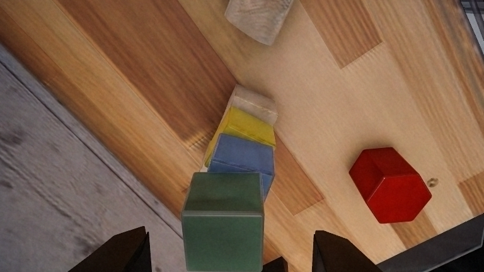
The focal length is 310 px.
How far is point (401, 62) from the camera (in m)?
0.201
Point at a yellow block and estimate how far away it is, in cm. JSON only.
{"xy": [240, 124], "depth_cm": 16.1}
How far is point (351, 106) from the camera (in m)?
0.214
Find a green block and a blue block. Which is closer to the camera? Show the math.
Green block: pixel (231, 213), depth ≈ 10.7 cm
Blue block: pixel (241, 158), depth ≈ 13.7 cm
Comparison: 10.7 < 13.7
Closer to the camera: green block
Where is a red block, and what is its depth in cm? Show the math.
Location: (383, 174)
Edge pixels: (366, 149), (413, 219)
Apparent span = √((413 − 366)² + (219 − 149)²) = 84 px
Actual span ≈ 5.5 cm
Distance from the camera = focal length × actual span / apparent span = 310 × 5.5 / 84 = 20.3 cm
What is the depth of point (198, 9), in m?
0.188
